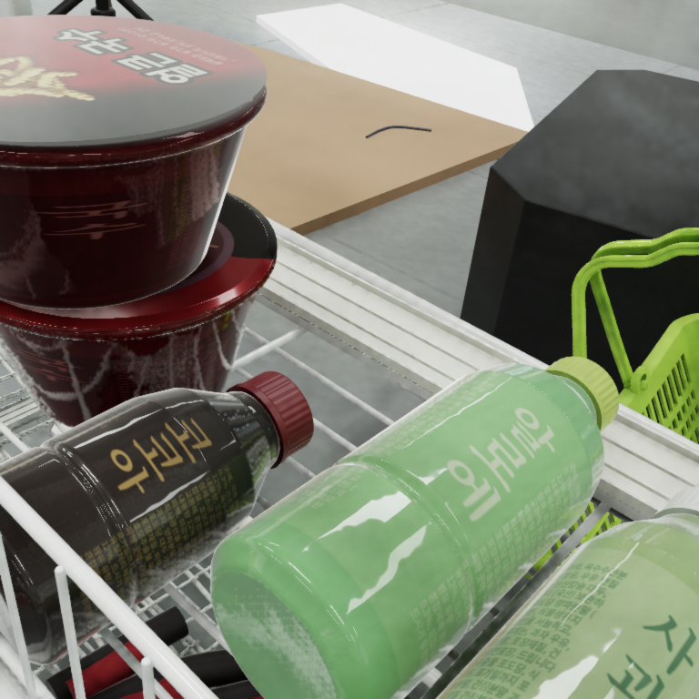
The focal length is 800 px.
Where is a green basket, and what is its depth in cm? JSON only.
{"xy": [665, 353], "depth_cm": 68.0}
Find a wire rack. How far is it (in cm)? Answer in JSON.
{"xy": [144, 637], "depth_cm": 13.8}
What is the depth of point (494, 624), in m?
0.257
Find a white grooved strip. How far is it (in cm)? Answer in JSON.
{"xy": [363, 357], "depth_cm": 36.2}
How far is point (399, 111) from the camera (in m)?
1.683
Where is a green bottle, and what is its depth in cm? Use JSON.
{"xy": [447, 535], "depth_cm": 21.2}
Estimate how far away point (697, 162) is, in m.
0.966
